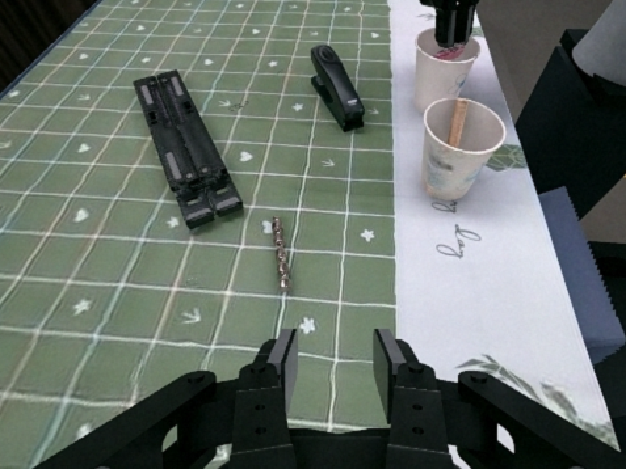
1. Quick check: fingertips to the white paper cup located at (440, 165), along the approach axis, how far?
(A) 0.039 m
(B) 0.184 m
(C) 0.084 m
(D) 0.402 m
(B) 0.184 m
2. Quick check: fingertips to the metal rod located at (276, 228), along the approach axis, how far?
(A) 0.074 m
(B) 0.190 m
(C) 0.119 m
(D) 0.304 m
(B) 0.190 m
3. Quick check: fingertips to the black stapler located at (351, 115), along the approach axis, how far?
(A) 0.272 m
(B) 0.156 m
(A) 0.272 m
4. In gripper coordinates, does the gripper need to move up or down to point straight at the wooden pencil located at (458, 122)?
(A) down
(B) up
(B) up
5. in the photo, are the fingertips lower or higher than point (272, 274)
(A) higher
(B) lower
(B) lower
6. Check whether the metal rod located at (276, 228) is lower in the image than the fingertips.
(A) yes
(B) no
(B) no
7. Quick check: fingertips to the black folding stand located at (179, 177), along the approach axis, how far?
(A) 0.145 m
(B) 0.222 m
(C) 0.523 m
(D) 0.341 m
(B) 0.222 m
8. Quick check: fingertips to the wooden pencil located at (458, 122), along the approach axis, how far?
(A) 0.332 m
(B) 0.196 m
(B) 0.196 m
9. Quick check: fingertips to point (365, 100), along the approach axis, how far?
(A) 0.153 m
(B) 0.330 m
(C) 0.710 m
(B) 0.330 m
